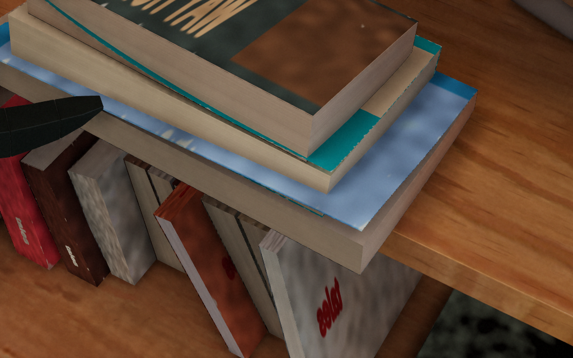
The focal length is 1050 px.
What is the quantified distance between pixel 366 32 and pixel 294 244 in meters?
0.247

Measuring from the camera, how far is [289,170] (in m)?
0.511

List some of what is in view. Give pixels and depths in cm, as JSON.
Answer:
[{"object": "paperback book", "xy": [192, 119], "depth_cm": 52.5}, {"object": "grey book", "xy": [109, 215], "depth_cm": 88.5}]

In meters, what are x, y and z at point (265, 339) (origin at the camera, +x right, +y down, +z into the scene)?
(-0.018, 0.141, 0.916)

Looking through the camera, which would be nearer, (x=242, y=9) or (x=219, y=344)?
(x=242, y=9)

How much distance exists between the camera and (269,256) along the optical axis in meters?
0.737

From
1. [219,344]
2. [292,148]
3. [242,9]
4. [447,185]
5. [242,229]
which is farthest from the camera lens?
[219,344]

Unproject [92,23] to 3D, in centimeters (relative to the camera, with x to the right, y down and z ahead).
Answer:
(-9.8, -7.8, 52.8)

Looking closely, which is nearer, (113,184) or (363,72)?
(363,72)

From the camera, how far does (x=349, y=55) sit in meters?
0.518

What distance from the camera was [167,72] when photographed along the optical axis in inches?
20.41

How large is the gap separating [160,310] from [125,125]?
40.3 centimetres

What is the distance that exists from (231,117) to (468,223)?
14.9cm

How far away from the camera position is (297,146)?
0.497 metres

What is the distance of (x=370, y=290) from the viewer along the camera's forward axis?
88.1 cm

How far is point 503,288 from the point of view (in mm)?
548

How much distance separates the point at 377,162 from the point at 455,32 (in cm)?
17.8

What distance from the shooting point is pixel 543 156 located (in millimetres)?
610
